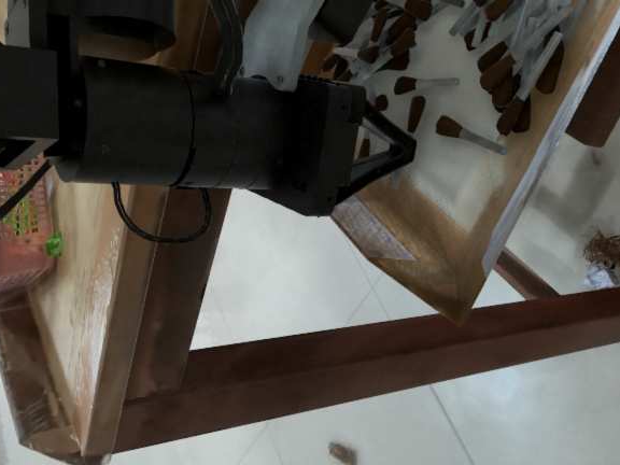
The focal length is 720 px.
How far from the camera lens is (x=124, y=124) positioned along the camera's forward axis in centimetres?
31.2

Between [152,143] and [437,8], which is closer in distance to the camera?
[152,143]

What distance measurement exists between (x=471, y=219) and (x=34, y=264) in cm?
37.6

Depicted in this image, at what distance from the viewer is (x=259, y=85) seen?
0.36m

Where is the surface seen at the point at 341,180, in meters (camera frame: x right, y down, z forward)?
(0.016, -0.026, 0.355)

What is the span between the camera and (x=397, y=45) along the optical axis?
454 millimetres

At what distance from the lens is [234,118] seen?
0.34 meters

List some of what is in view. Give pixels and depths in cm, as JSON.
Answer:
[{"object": "pink basket", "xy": [22, 263], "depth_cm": 58.8}]

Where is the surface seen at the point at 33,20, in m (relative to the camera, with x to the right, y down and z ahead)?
(-0.112, -0.086, 0.298)

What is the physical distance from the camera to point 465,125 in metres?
0.41

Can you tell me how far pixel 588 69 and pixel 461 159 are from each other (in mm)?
102

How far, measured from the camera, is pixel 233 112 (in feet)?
1.12

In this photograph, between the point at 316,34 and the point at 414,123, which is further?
the point at 414,123

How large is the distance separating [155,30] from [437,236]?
191 millimetres

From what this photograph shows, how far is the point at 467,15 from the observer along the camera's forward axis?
42.0cm

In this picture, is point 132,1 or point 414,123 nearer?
point 132,1

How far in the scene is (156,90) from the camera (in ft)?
1.06

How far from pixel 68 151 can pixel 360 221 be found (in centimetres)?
17.5
